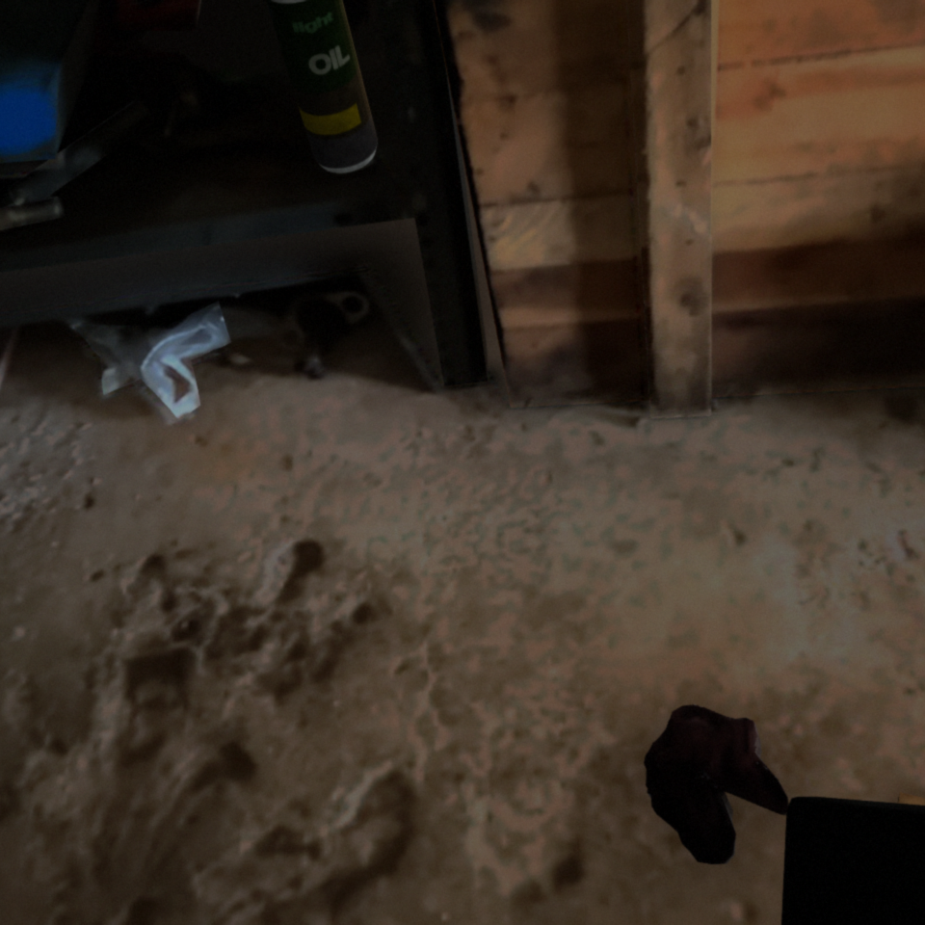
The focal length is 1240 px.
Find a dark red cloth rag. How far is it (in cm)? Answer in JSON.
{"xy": [720, 765], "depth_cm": 76.0}
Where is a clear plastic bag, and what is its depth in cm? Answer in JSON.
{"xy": [122, 354], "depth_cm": 111.7}
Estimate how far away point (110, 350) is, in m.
1.13
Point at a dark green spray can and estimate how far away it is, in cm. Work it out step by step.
Position in the image: (323, 73)
Endpoints: (293, 90), (360, 70)
Size in pixels = √((360 - 293)² + (90 - 70)²) = 70 px
True size ≈ 4.9 cm
Depth = focal length · true size / size in pixels = 1240 · 4.9 / 70 = 86.8 cm
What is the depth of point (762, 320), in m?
0.91
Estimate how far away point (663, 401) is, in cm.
96.5
